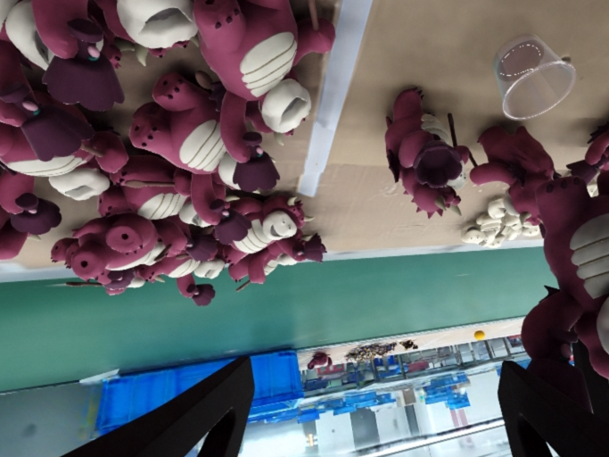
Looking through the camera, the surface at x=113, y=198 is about 9 in away.
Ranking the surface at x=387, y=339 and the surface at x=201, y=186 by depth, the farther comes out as the surface at x=387, y=339.
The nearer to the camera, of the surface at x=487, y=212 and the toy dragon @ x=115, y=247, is the toy dragon @ x=115, y=247.
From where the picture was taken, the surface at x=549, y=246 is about 5 in away.
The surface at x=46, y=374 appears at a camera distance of 31 in.
